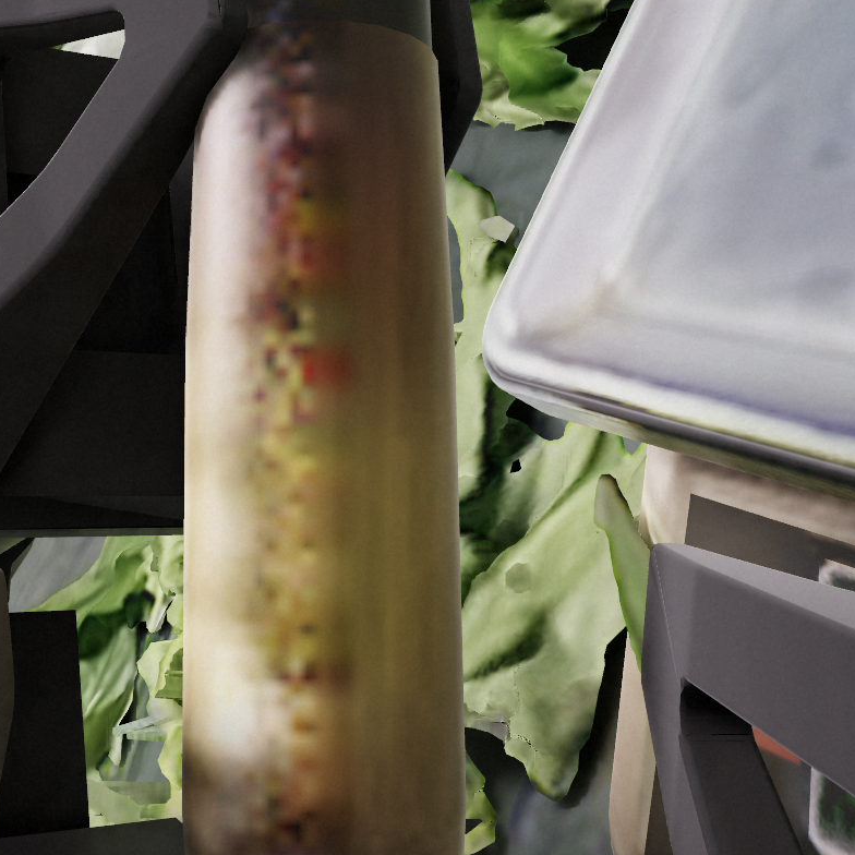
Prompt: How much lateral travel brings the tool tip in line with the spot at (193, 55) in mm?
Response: 12 mm left

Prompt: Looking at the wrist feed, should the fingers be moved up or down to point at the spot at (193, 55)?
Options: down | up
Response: up

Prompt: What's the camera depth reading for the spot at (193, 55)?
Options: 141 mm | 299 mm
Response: 141 mm

